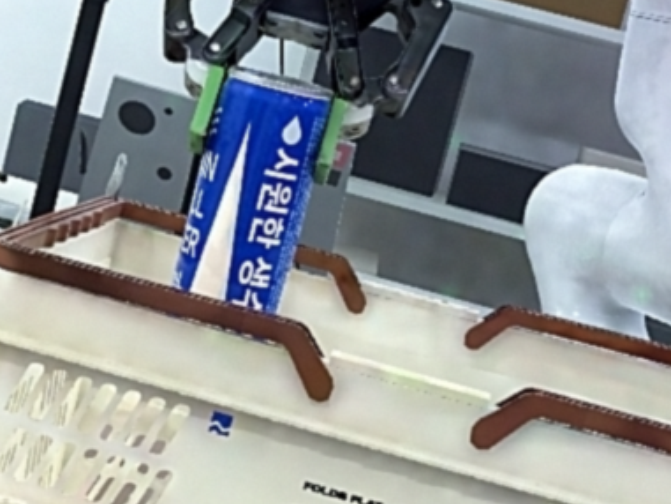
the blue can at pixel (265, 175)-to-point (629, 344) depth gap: 18 cm
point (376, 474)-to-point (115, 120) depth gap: 144 cm
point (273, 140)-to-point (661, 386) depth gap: 19 cm
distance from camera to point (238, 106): 70 cm
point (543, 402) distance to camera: 64 cm
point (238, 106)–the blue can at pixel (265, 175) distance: 3 cm
